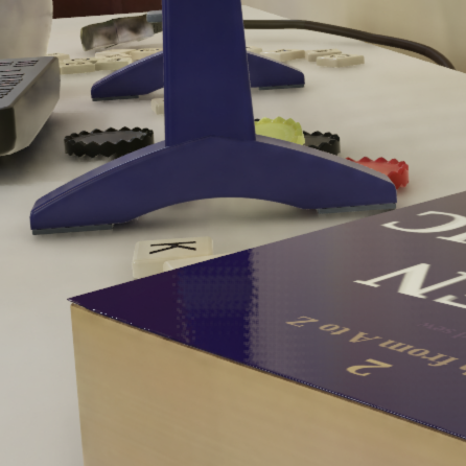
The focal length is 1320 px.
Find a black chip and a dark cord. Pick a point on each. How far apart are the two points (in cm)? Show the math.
Black chip: at (107, 146), depth ≈ 46.9 cm
Dark cord: at (338, 31), depth ≈ 82.5 cm
Difference in the image plane ≈ 11.5 cm
Depth difference = 82.5 - 46.9 = 35.6 cm
Total distance = sqrt(difference in the image plane^2 + depth difference^2) = sqrt(11.5^2 + 35.6^2) = 37.4 cm
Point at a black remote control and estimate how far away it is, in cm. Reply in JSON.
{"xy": [19, 101], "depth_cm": 44.6}
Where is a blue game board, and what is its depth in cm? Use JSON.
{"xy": [208, 133], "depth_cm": 35.9}
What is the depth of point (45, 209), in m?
0.357
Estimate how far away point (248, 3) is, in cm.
187.9
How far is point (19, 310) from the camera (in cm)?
29.1
